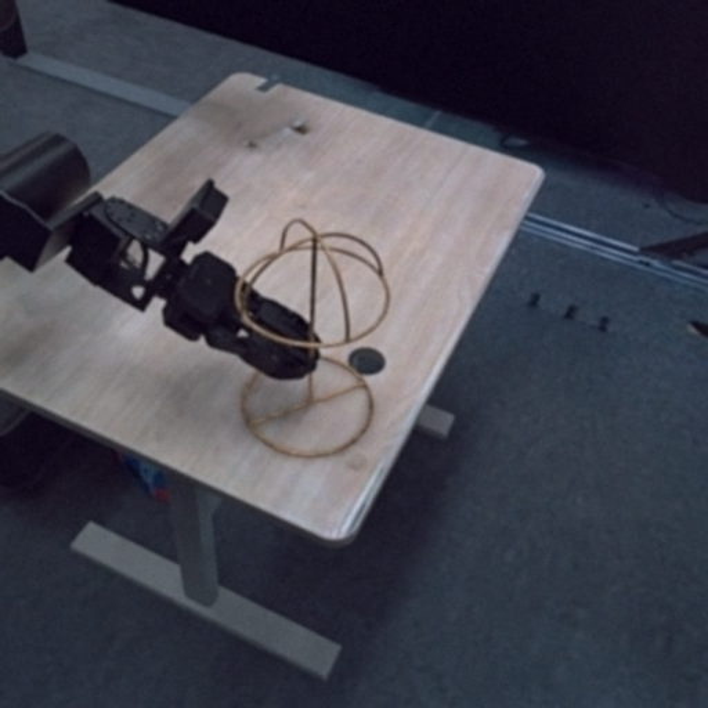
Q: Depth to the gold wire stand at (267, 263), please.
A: It's about 30.0 inches away.
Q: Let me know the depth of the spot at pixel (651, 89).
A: Around 91.4 inches.
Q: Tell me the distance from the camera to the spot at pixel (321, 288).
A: It's 43.0 inches away.
